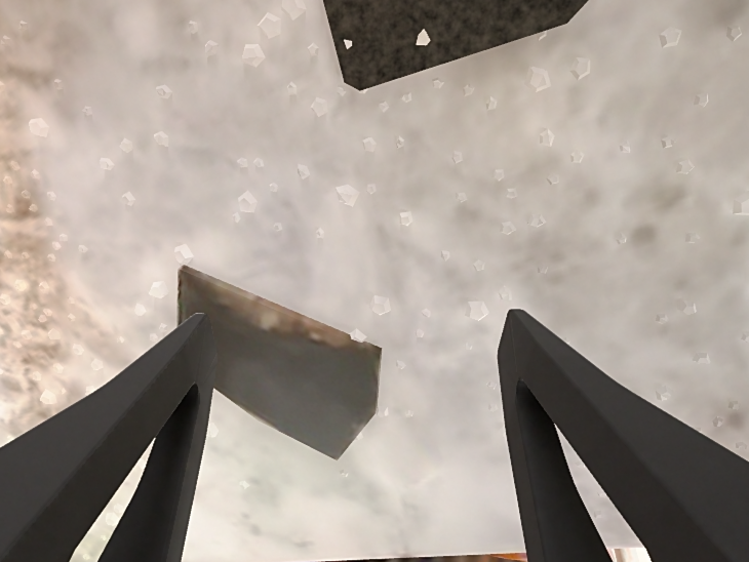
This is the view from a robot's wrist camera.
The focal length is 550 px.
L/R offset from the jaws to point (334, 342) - left: 0.8 centimetres
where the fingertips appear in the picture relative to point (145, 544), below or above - above
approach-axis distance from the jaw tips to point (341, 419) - 4.4 centimetres
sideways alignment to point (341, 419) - left: 0.6 centimetres
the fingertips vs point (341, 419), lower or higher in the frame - higher
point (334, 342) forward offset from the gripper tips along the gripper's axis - 5.4 centimetres
